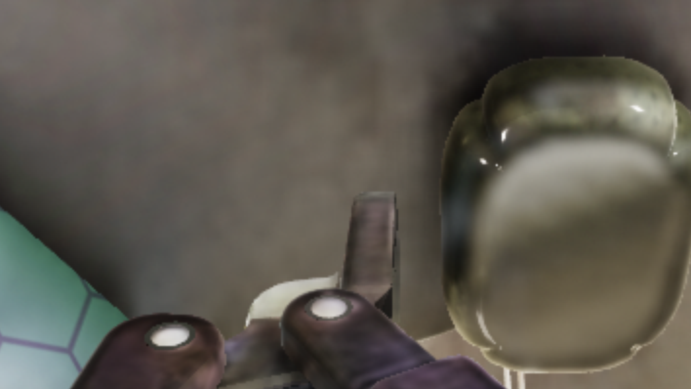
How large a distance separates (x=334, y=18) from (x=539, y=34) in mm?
36

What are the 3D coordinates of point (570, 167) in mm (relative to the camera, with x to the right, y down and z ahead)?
(37, -4, 159)

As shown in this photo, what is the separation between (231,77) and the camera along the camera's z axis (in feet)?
0.583

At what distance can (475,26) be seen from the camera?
168 millimetres

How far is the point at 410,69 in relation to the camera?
0.572ft

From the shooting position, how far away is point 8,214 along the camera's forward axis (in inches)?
7.83

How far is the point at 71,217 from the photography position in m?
0.200

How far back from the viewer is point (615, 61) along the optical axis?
161mm

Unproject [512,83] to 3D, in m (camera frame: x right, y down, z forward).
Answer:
(0.028, -0.018, 0.160)

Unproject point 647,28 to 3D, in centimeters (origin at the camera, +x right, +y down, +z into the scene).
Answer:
(5.2, -2.9, 16.7)

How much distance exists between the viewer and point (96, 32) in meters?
0.174

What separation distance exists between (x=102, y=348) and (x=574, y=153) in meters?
0.082

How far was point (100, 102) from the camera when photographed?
0.183 meters

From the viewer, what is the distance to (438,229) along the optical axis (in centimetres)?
19.7
